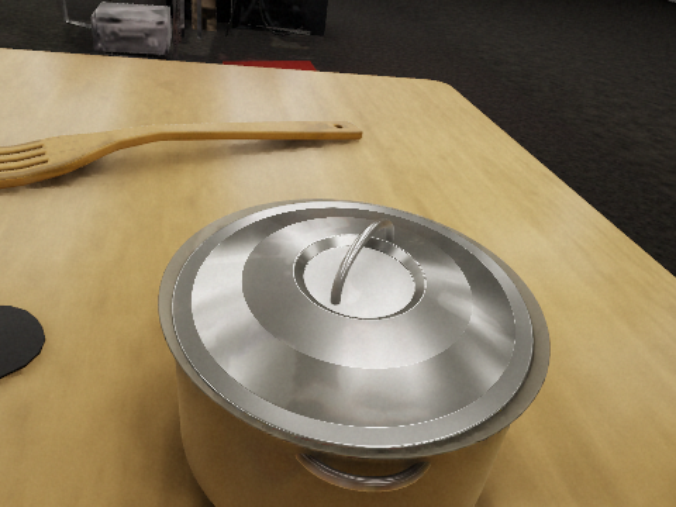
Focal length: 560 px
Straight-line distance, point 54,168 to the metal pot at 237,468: 242 mm.
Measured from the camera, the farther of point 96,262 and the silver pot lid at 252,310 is point 96,262.
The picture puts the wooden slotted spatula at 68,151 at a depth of 333 mm.
